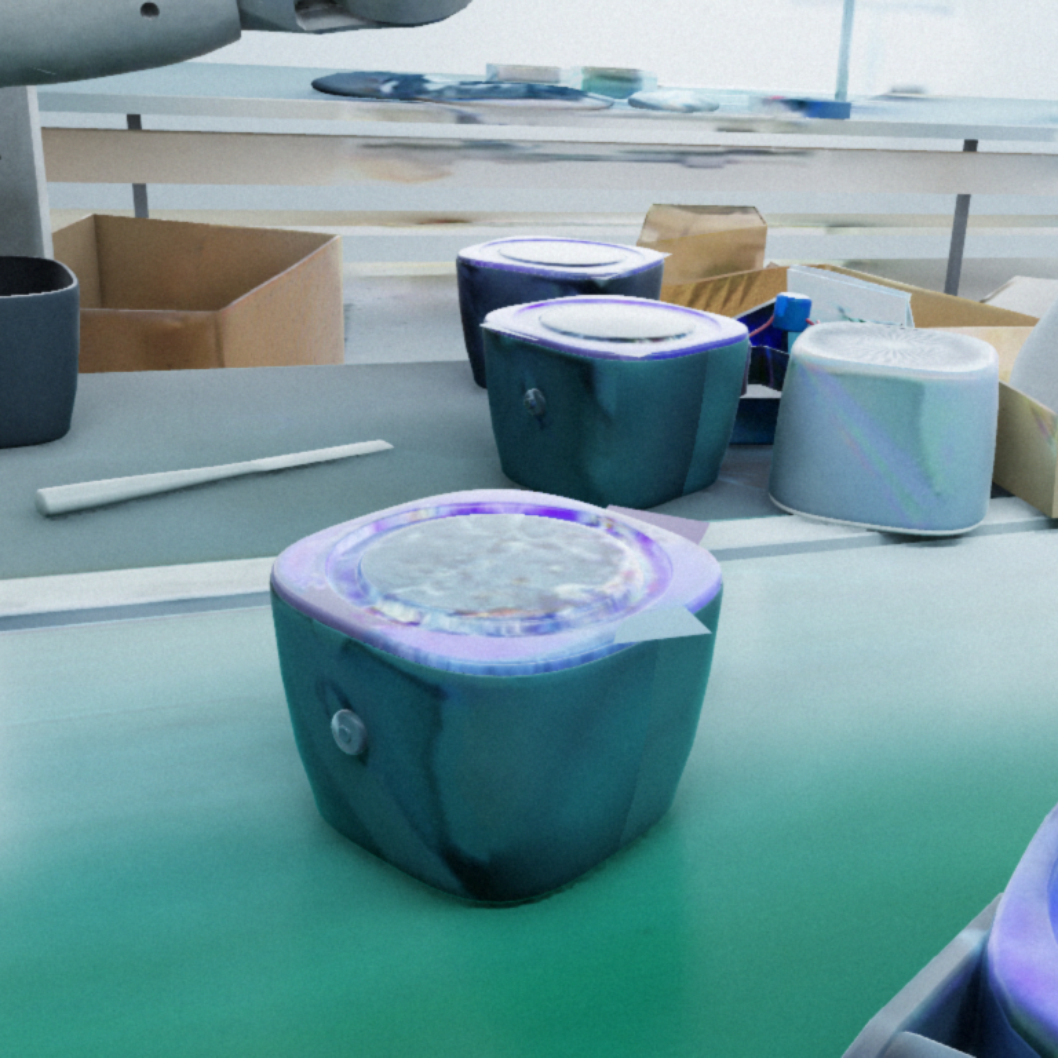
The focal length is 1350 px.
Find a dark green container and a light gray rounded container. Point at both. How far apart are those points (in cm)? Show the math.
Dark green container: pixel (588, 431), depth ≈ 79.3 cm
Light gray rounded container: pixel (889, 456), depth ≈ 80.2 cm
Gap in the image plane ≈ 17.8 cm
Depth gap = 80.2 - 79.3 = 0.9 cm
Distance = sqrt(gap in the image plane^2 + depth gap^2) = sqrt(17.8^2 + 0.9^2) = 17.8 cm
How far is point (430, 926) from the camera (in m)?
0.46
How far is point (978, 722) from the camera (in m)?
0.62
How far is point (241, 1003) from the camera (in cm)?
42.2
